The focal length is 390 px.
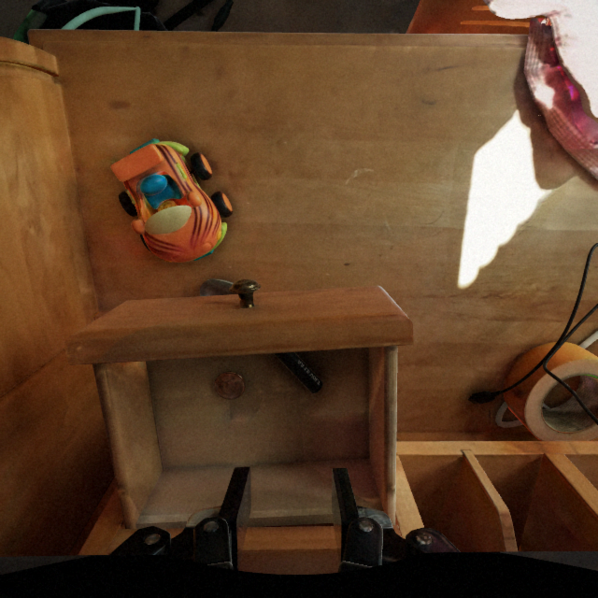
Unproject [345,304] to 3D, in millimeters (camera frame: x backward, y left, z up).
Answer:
(-256, -31, -3)

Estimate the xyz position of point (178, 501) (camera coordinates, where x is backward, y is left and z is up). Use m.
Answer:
(-0.292, 0.091, -0.153)

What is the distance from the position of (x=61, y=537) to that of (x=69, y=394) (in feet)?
0.458

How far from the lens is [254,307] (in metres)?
0.261

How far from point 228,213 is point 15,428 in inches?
10.58

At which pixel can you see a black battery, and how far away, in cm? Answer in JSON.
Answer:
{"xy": [306, 377], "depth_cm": 28.9}

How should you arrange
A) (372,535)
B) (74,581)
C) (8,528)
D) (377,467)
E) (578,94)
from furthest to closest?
(578,94) → (8,528) → (377,467) → (372,535) → (74,581)

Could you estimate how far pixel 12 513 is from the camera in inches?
12.53

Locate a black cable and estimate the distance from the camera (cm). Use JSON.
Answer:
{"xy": [476, 398], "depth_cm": 49.2}

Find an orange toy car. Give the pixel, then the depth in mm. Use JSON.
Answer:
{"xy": [166, 229], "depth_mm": 371}

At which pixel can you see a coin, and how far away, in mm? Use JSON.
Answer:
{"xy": [235, 386], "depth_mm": 304}

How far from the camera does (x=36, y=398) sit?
34.9 centimetres

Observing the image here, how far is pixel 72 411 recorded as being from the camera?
15.91 inches

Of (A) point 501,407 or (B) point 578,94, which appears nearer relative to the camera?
(B) point 578,94

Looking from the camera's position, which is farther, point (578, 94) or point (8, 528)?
point (578, 94)

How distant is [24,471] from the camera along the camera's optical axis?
0.333 meters

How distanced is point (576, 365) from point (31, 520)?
56.8 cm

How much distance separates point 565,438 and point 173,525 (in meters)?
0.452

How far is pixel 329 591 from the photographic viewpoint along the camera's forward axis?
1.5 cm

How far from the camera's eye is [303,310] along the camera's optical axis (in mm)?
247

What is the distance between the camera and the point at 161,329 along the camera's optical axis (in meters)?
0.231
